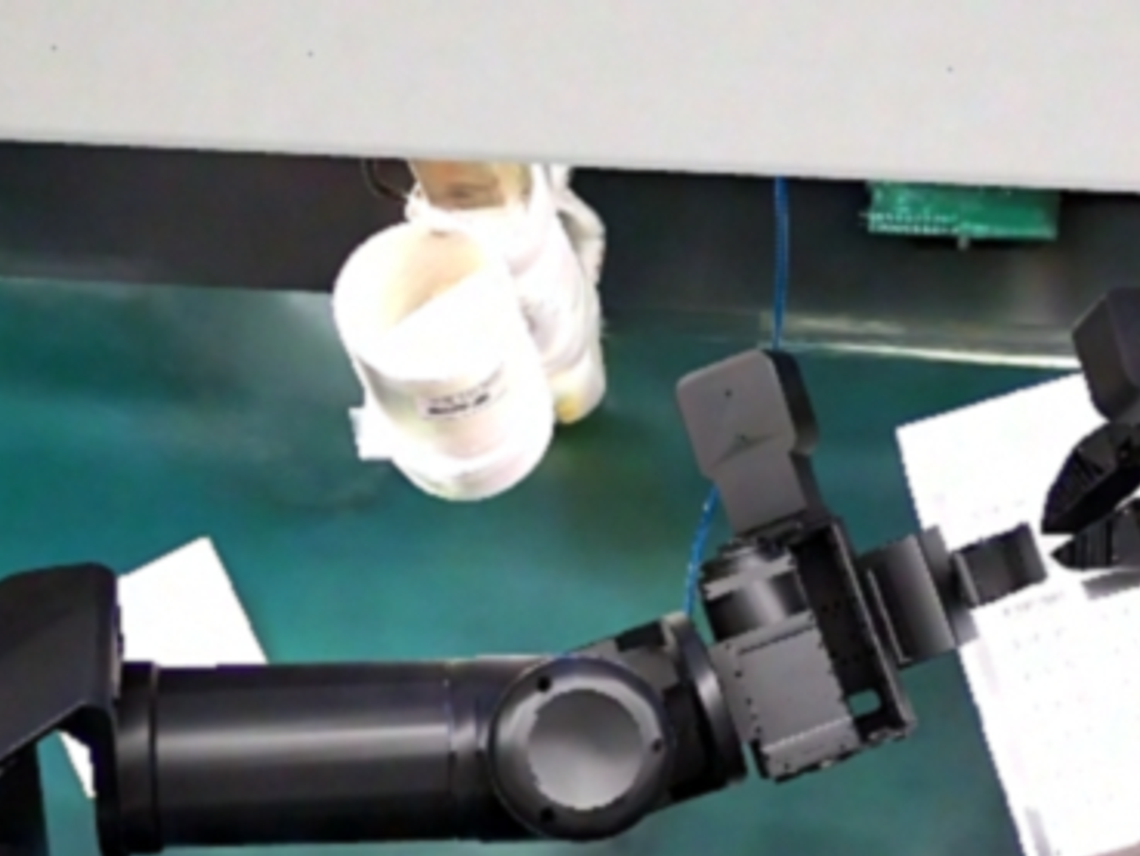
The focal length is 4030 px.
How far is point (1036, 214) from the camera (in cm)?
195.8
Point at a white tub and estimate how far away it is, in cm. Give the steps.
Pixel: (390, 313)
Opposite edges: (365, 387), (525, 332)
Size in pixels = √((525 - 365)² + (387 - 332)²) = 169 px
True size ≈ 7.3 cm
Distance from the camera = focal length × true size / size in pixels = 4030 × 7.3 / 169 = 174.1 cm
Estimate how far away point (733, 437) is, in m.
1.71
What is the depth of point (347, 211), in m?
2.02
